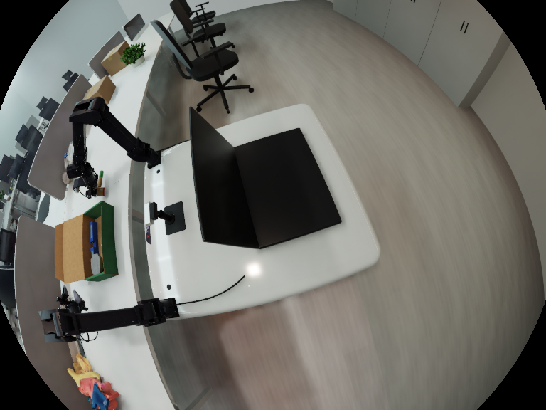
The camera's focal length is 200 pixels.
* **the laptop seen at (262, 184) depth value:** 0.632 metres.
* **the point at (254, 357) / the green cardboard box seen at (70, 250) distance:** 1.261 metres.
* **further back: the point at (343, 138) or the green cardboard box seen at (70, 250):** The point at (343, 138).
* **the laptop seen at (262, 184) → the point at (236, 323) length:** 1.041 metres.
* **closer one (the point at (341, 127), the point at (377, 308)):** The point at (377, 308).
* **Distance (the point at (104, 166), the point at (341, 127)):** 1.798 metres.
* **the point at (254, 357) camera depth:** 1.072 metres.
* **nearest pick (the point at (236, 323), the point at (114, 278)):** The point at (114, 278).
